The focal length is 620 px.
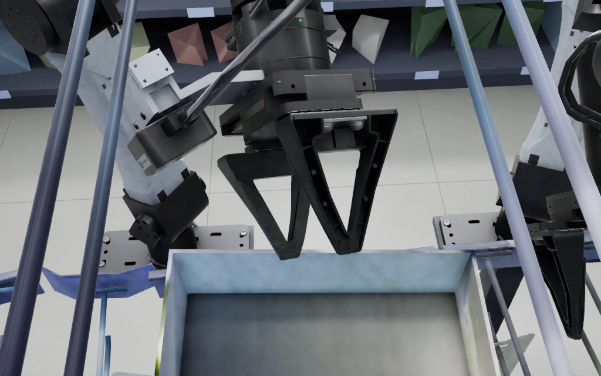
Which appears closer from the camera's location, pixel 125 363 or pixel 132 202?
pixel 132 202

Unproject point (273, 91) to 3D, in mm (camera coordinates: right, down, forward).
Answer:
(-15, -53, 341)

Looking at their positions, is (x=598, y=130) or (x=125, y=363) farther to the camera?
(x=125, y=363)

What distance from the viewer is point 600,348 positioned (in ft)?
5.729

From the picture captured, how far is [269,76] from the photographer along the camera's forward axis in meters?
0.333

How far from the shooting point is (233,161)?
1.348ft

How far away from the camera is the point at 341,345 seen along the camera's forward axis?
48.4 cm

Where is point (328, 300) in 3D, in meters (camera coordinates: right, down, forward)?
(0.023, 0.092, 0.507)

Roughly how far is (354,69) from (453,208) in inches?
71.15

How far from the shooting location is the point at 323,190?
33.7 centimetres

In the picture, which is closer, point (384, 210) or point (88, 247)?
point (88, 247)

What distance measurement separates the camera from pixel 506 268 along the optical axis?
854mm

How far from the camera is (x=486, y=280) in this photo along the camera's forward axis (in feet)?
2.978

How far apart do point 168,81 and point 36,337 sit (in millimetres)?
1707

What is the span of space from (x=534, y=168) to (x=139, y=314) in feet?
4.689

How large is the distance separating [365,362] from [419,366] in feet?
0.137

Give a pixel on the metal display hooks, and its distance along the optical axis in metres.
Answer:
(469, 246), 0.527 metres

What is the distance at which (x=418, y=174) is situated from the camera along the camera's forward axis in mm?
2186
